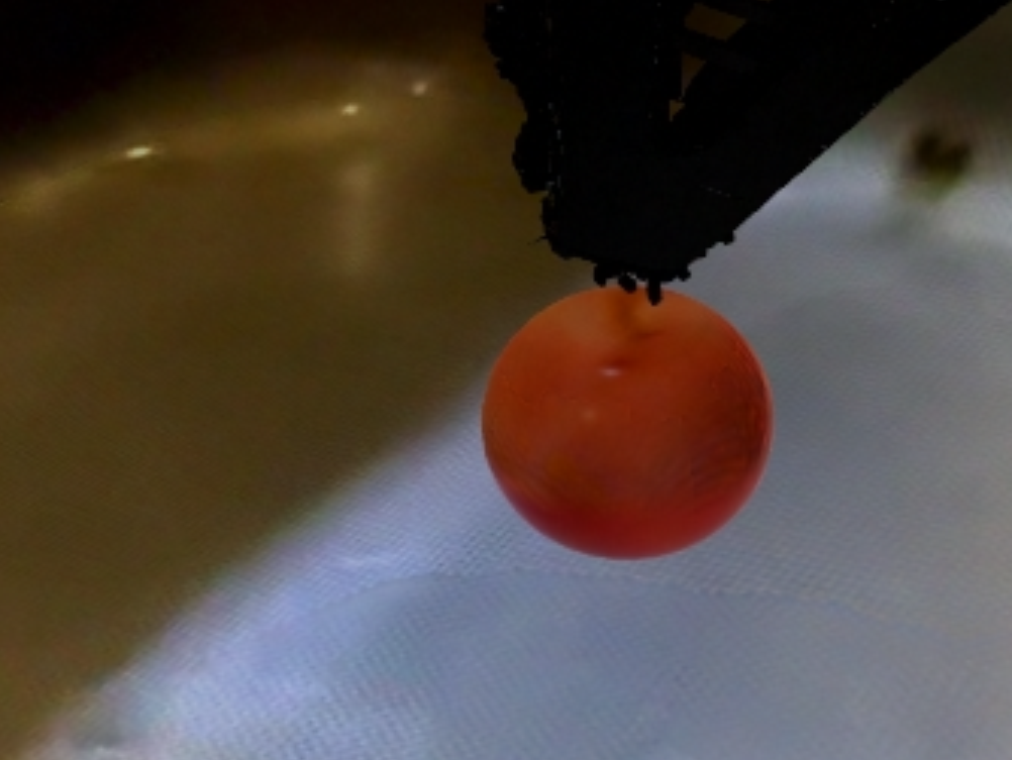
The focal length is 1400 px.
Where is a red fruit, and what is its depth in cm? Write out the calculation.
Position in the image: (683, 443)
Edges: (481, 422), (775, 422)
Size in the image = 775 − 481 = 294 px
Real size ≈ 3.9 cm
Distance = focal length × real size / size in the image = 1400 × 3.9 / 294 = 18.6 cm
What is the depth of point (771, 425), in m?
0.187
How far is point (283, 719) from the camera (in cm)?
17.8
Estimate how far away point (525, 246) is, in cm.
28.1
